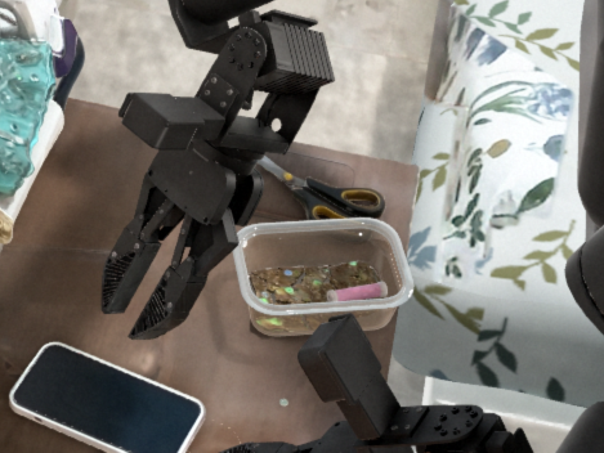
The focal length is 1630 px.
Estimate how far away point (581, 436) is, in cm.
100.9
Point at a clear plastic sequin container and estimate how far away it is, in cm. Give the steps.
Position in the image: (330, 246)
Endpoints: (238, 281), (410, 271)
Span in pixels = √((410 − 238)² + (281 − 271)²) = 172 px
Real span ≈ 15.9 cm
Depth = focal length × real span / span in pixels = 1630 × 15.9 / 172 = 150.7 cm
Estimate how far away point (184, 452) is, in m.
1.371
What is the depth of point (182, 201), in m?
1.289
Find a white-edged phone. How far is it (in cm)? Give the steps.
Position in the image: (93, 395)
Endpoints: (23, 372), (191, 441)
Span in pixels = √((191 − 23)² + (441 − 372)²) = 182 px
Real span ≈ 16.2 cm
Depth = focal length × real span / span in pixels = 1630 × 16.2 / 182 = 145.1 cm
